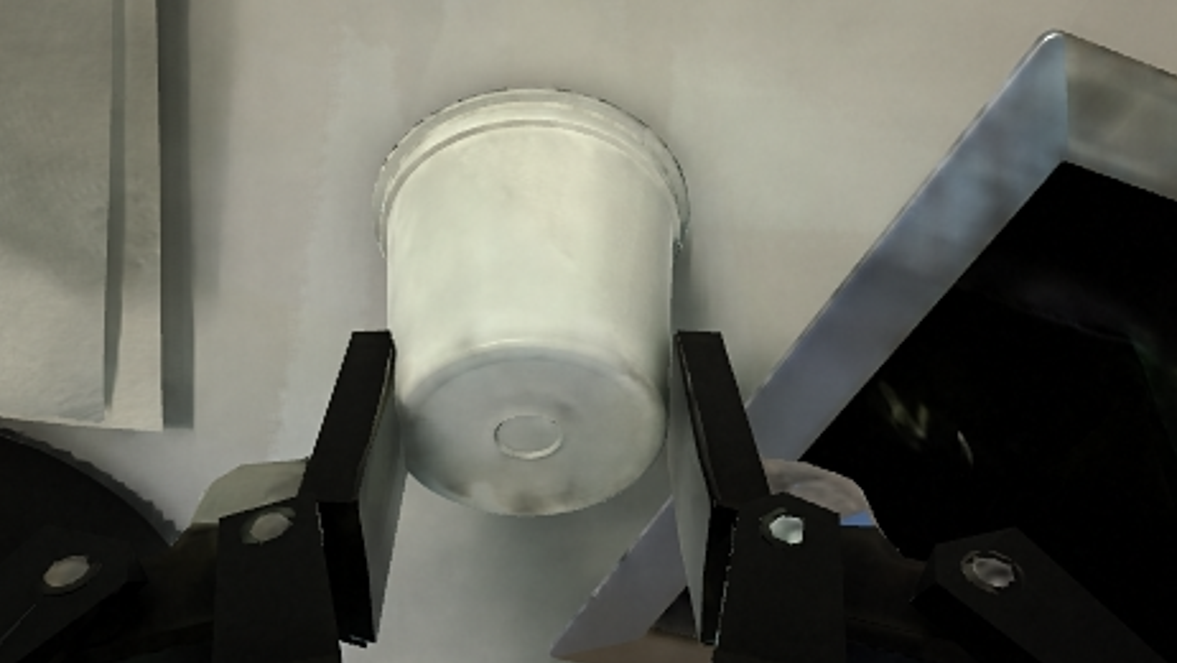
the small white cup seen at <569, 207> width: 0.04 m.
physical length of the small white cup seen at <569, 207>: 0.06 m.
depth at the small white cup seen at <569, 207>: 0.15 m.
